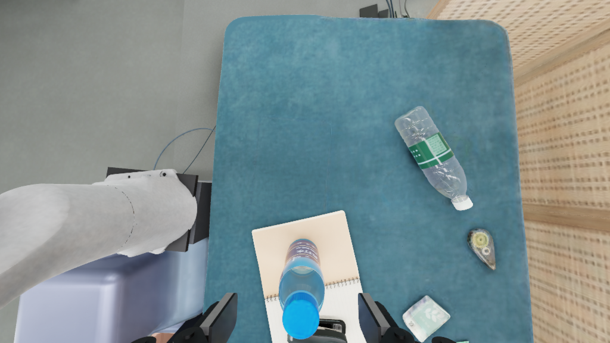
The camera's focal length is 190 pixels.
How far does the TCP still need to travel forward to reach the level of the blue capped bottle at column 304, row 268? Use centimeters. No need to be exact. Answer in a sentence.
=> Only counting the approach direction, the blue capped bottle at column 304, row 268 is forward of the fingertip plane by 13 cm.
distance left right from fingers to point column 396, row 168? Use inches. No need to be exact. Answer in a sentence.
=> The left/right gap between the gripper fingers and point column 396, row 168 measures 9 in right.
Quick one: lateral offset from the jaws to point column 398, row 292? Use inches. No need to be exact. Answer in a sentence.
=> The sideways correction needed to align the end effector with point column 398, row 292 is 8 in right.
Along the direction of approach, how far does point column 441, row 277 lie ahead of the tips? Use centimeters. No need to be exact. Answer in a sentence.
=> In the gripper's forward direction, the gap from the tips to point column 441, row 277 measures 29 cm.
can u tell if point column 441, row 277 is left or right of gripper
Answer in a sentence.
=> With the gripper as reference, point column 441, row 277 sits to the right.
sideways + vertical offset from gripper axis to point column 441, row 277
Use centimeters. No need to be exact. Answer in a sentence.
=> The in-plane displacement from the gripper axis to point column 441, row 277 amounts to 31 cm right and 10 cm down.
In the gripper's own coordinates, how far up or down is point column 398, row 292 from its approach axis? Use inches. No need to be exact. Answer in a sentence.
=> For the arm to point straight at point column 398, row 292, its up/down shift in the gripper's own frame is 5 in down.
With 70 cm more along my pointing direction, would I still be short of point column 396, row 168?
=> no
